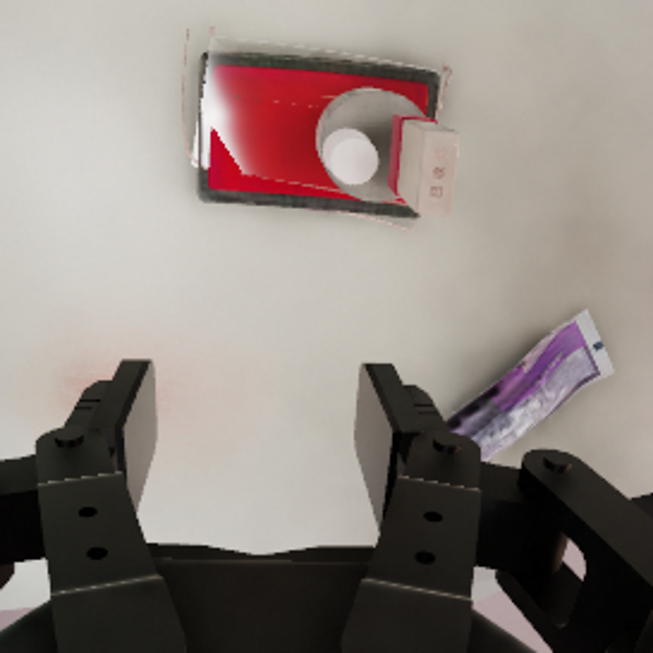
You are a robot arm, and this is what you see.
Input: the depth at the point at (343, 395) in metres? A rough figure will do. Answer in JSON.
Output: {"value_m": 0.44}
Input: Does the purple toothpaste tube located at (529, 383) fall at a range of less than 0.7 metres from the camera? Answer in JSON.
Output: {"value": true}
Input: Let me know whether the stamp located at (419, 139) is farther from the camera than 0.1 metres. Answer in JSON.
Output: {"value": true}
